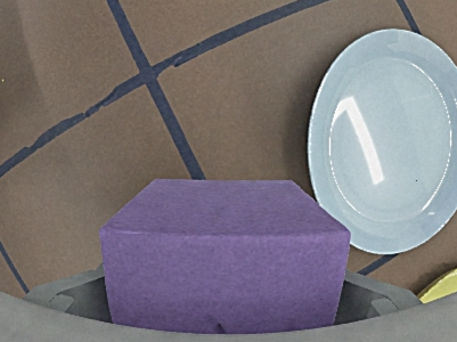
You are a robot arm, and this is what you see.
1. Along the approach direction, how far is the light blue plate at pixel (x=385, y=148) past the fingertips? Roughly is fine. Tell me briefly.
Roughly 11 centimeters.
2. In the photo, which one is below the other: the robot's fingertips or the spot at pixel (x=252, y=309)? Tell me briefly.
The spot at pixel (x=252, y=309) appears below the robot's fingertips in the photo.
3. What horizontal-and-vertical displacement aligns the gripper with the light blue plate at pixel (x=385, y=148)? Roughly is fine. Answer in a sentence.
Shift 13 centimeters right and 4 centimeters up.
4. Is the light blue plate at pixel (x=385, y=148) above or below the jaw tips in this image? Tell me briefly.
In the image, the light blue plate at pixel (x=385, y=148) is above the jaw tips.
